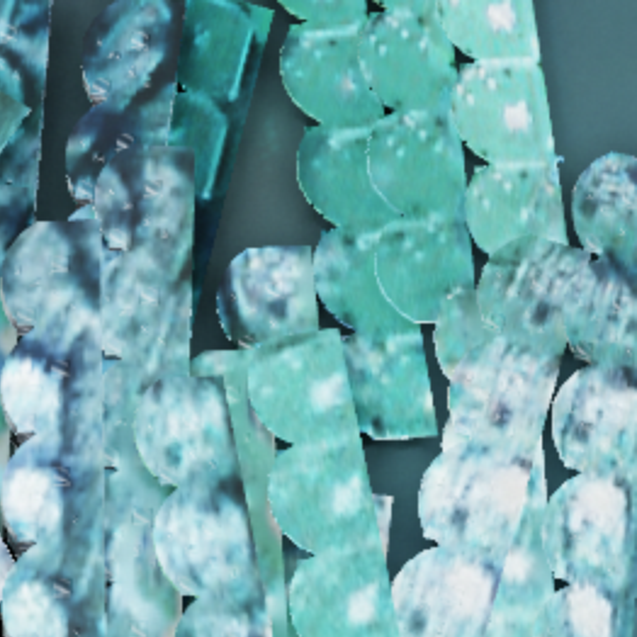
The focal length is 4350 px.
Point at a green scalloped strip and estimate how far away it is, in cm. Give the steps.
Position in the image: (412, 251)
Endpoints: (367, 164), (463, 157)
Span in the image = sqrt((463 - 367)^2 + (164 - 157)^2) = 96 px
Actual span: about 2.3 cm
Distance from the camera = focal length * actual span / span in the image = 4350 * 2.3 / 96 = 104.2 cm
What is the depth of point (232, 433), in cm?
96.5
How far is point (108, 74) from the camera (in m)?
1.00
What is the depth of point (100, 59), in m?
1.00
